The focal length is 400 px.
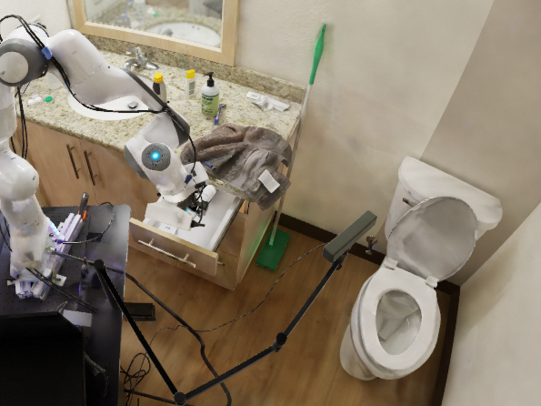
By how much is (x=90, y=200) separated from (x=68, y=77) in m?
1.128

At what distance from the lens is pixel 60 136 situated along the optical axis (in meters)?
1.480

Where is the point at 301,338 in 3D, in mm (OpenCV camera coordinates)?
(159, 642, 1868)

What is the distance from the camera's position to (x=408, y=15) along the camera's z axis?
1.231 metres

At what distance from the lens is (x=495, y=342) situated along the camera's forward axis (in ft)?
4.748

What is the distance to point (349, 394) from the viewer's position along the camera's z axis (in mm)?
1720

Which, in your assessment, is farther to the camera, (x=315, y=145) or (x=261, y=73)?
(x=315, y=145)

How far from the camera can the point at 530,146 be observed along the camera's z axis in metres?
1.367

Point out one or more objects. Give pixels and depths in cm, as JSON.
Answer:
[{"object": "toilet seat", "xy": [429, 319], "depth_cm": 156.2}, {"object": "grey brown towel", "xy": [235, 147], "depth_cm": 130.6}, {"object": "toilet lid", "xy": [450, 242], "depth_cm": 152.8}, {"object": "laptop", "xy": [25, 382], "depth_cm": 77.3}, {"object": "toilet tank", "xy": [417, 184], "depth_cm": 149.8}]

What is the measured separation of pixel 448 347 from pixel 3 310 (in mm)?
1992

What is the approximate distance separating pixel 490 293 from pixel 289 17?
4.835 feet

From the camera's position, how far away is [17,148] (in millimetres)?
1644

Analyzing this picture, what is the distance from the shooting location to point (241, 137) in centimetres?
132.5

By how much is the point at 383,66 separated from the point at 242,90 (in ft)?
1.917

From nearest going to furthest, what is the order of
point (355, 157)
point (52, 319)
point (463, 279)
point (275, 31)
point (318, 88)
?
point (52, 319)
point (275, 31)
point (318, 88)
point (355, 157)
point (463, 279)

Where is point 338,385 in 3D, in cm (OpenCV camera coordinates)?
(33.9, 83.7, 174.2)

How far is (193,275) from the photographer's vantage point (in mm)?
1992

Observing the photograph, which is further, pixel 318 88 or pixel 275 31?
pixel 318 88
